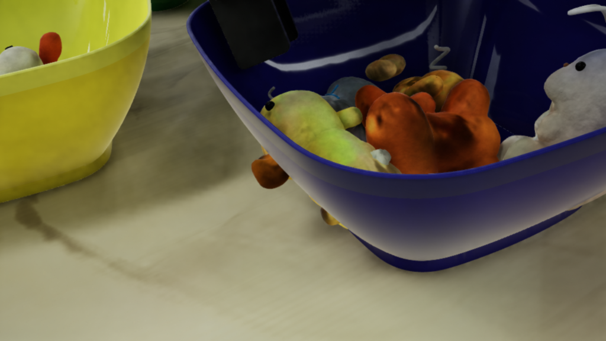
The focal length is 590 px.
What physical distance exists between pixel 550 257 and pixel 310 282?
100mm

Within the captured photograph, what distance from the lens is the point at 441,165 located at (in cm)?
25.7

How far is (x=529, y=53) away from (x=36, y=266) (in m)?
0.269

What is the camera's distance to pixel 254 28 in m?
0.226

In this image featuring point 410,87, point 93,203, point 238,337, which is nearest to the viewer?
point 238,337

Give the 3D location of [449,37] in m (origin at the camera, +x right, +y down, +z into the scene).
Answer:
(0.085, -0.078, 0.345)

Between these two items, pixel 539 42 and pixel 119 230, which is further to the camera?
pixel 539 42

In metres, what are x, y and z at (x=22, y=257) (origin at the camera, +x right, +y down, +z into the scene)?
(-0.130, 0.040, 0.275)

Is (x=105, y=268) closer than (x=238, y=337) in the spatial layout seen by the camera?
No

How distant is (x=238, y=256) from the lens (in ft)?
0.858

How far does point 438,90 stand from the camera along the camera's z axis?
281mm

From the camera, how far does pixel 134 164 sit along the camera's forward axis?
1.087 feet

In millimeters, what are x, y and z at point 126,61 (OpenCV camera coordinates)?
(-80, -50, 269)

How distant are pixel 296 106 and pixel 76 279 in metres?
0.122

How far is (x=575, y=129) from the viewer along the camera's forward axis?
0.794 ft

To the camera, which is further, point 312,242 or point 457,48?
point 457,48

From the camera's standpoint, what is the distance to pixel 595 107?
0.235m

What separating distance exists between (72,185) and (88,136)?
4.4 centimetres

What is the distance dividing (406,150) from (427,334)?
0.073 m

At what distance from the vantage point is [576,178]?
7.18 inches

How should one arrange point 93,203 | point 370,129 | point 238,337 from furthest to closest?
point 93,203 → point 370,129 → point 238,337

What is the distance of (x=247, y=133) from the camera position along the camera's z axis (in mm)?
347

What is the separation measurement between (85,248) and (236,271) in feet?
0.250
